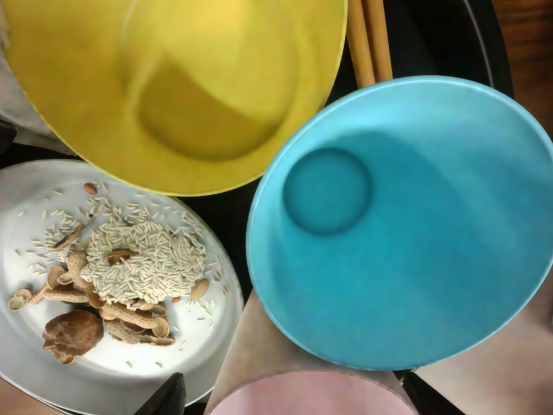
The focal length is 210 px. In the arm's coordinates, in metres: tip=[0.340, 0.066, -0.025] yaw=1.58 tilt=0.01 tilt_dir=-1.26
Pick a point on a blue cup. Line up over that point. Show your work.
Blue cup: at (376, 272)
Spot straight below the gripper: (286, 293)
Offset right in the image ≈ 0.038 m
Offset up in the image ≈ 0.043 m
Image right, in the arm's axes = (cos(yaw), sin(yaw)) = (cos(1.58), sin(1.58)) = (-0.009, 1.000)
Image up, in the arm's axes = (-sin(yaw), cos(yaw)) = (-1.000, -0.009)
Move = offset right × image right + offset up × image up = 0.038 × (-0.009, 1.000) + 0.043 × (-1.000, -0.009) = (-0.043, 0.038) m
New position = tip + move = (0.340, 0.066) + (-0.043, 0.038) = (0.297, 0.104) m
Distance to move = √((-0.043)² + 0.038²) = 0.057 m
Already lined up (within 0.02 m)? 0.057 ≥ 0.02, so no
